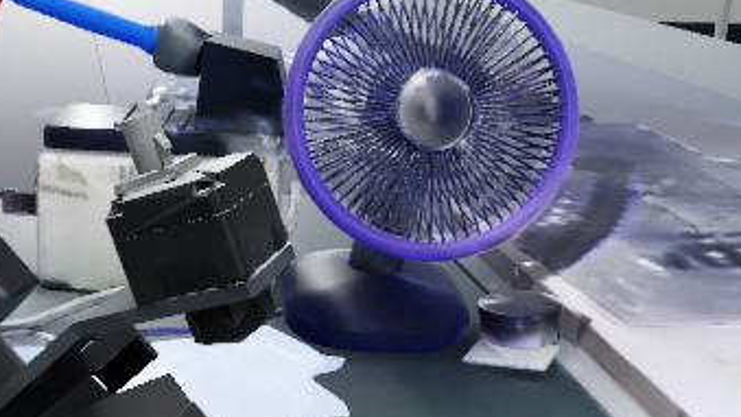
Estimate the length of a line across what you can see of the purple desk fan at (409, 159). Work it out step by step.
Actual span ≈ 13.4 cm
Endpoints: (290, 159), (572, 159)
Span in pixels = 572 − 290 = 282 px
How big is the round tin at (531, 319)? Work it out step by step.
Actual span ≈ 4.1 cm
Endpoints: (481, 319), (559, 319)
Span in pixels = 559 − 481 = 78 px
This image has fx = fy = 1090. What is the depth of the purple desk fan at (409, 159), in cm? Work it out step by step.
Distance = focal length × actual span ÷ span in pixels = 1090 × 13.4 ÷ 282 = 51.8 cm
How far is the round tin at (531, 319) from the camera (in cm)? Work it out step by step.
Distance = focal length × actual span ÷ span in pixels = 1090 × 4.1 ÷ 78 = 57.3 cm
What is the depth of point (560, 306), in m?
0.583
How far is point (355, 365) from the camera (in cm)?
56.6
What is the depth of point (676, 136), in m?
1.025
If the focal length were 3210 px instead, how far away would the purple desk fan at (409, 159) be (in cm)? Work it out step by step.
Distance = focal length × actual span ÷ span in pixels = 3210 × 13.4 ÷ 282 = 152.5 cm
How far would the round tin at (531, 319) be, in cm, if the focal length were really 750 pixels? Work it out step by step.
Distance = focal length × actual span ÷ span in pixels = 750 × 4.1 ÷ 78 = 39.4 cm
